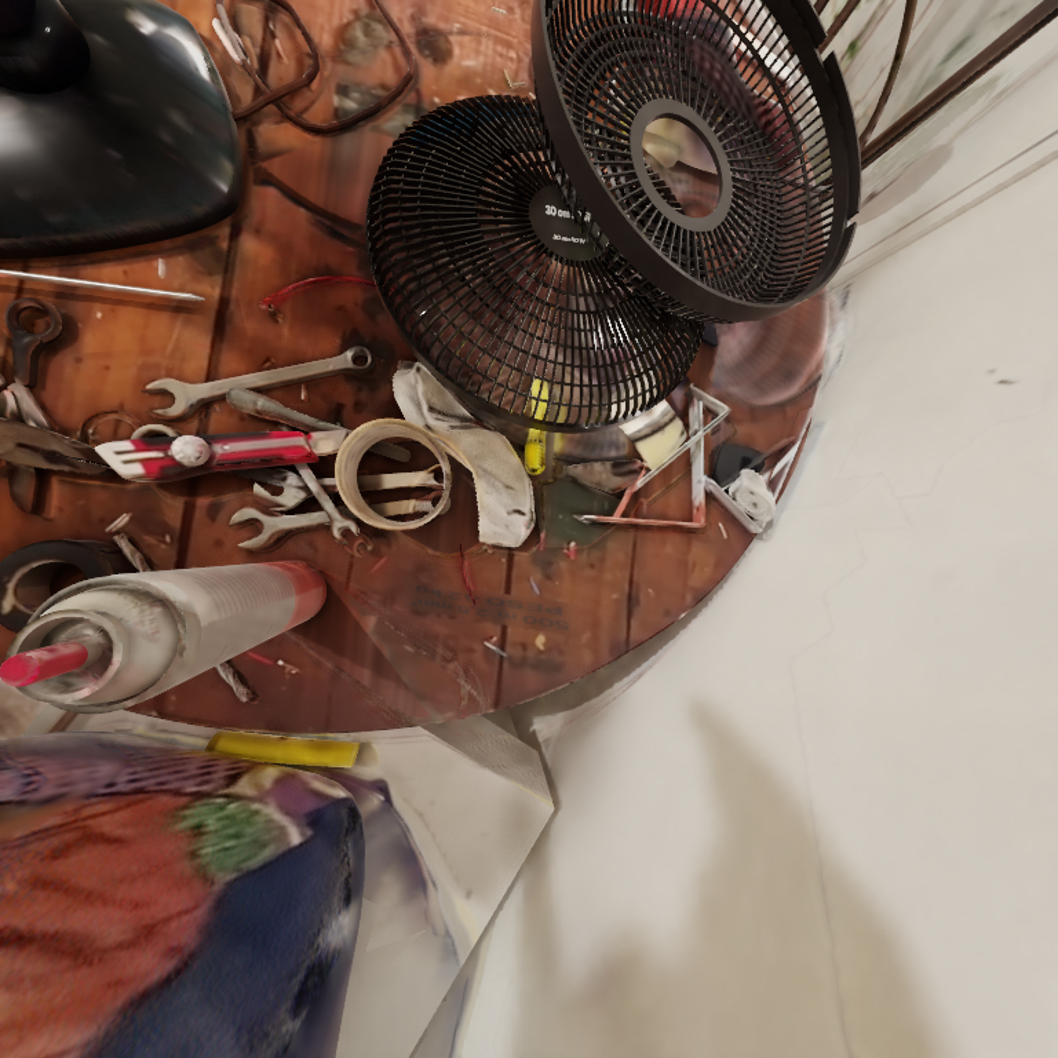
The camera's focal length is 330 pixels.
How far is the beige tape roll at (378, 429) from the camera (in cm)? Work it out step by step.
True span ≈ 8.3 cm
Opposite edges: (393, 418), (393, 530)
Apparent span = 530 − 418 = 112 px
Depth = focal length × true span ÷ apparent span = 330 × 8.3 ÷ 112 = 24.5 cm
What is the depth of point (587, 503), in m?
0.344
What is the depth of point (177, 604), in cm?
13.8
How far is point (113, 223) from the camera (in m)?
0.251
